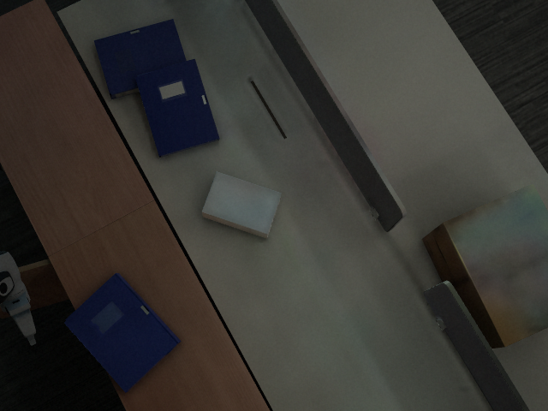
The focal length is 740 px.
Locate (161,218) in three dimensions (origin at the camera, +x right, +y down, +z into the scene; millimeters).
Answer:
(-392, 46, 2555)

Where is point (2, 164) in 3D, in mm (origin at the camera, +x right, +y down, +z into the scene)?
(-954, -143, 2573)

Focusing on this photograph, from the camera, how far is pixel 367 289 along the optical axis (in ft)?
8.794

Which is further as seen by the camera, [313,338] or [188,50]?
[188,50]

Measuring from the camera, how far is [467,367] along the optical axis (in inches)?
103.65

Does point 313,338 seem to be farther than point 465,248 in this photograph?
Yes

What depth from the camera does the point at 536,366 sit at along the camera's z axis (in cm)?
264.5

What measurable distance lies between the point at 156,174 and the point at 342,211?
2.326 feet

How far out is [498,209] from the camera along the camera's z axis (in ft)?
8.071

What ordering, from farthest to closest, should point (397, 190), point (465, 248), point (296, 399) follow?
point (397, 190) → point (296, 399) → point (465, 248)

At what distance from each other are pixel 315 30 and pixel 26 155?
1.200 metres

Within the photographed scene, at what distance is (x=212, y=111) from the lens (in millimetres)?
2810

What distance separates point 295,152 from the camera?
2.788 metres

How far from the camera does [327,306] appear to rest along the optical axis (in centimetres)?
266.0

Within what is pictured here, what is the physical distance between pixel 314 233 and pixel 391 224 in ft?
0.955

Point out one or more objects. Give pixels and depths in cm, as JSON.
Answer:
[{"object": "white box", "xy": [258, 208], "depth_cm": 264.4}, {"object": "blue folder", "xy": [187, 99], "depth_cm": 274.6}]

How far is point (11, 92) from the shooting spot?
263.6cm

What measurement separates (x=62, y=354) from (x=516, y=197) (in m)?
2.061
